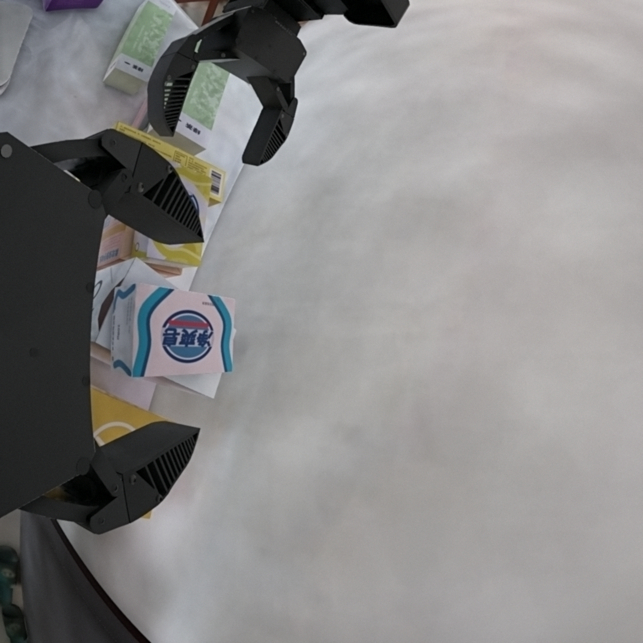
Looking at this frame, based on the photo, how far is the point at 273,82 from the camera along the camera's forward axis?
0.755 ft

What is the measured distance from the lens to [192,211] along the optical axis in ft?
0.459

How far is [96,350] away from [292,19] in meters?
0.339

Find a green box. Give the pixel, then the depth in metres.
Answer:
[144, 42], 0.277 metres

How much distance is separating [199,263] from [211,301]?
0.082m

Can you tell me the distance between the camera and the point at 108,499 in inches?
3.27

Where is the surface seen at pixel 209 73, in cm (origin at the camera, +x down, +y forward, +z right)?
(-32.6, 31.4, -14.7)

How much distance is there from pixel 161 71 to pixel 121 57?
23.8cm

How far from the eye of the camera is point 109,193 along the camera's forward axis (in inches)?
3.33

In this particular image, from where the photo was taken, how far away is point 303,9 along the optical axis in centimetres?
17.7

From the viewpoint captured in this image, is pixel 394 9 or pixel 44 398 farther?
pixel 394 9

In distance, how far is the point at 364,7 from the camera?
17.1 centimetres

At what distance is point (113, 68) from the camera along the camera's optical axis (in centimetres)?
25.4

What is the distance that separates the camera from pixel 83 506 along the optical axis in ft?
0.232

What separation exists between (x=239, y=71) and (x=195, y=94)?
4.96 inches

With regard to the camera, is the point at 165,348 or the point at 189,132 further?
the point at 189,132

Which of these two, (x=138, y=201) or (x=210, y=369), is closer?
(x=138, y=201)

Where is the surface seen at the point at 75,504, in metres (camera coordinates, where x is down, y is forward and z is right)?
(0.057, 0.068, -0.077)
